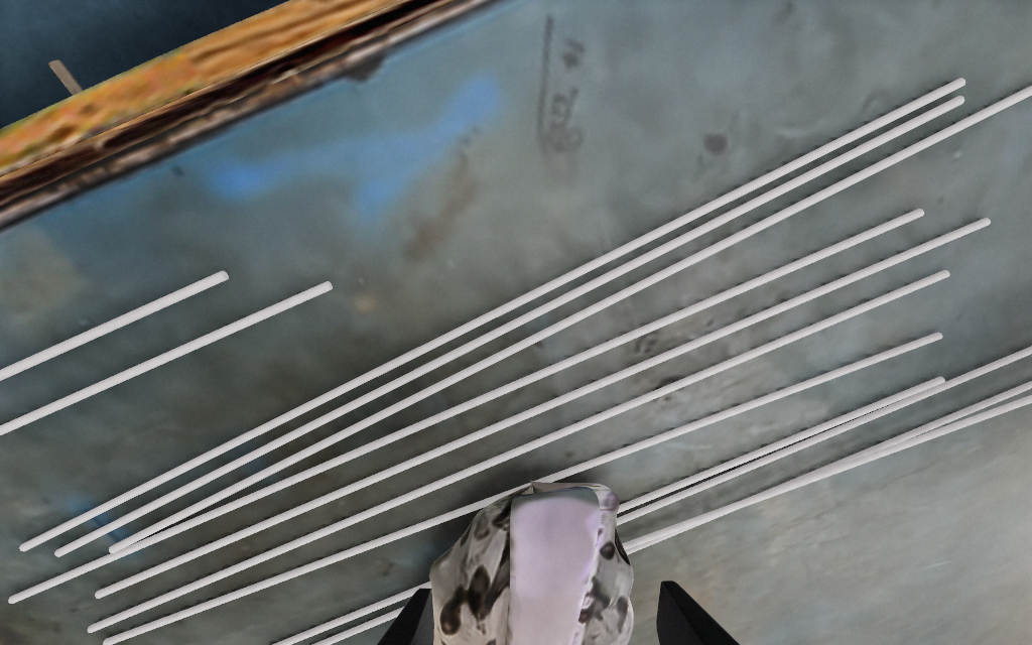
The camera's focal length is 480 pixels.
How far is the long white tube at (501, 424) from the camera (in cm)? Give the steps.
True size: about 31.0 cm
Endpoints: (94, 595), (989, 220)
Size in the image = sqrt((989 - 94)^2 + (595 - 220)^2) = 970 px
Depth = focal length * true size / size in the image = 480 * 31.0 / 970 = 15.3 cm
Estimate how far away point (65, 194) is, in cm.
10.7
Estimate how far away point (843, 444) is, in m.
0.187
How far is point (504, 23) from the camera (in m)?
0.106
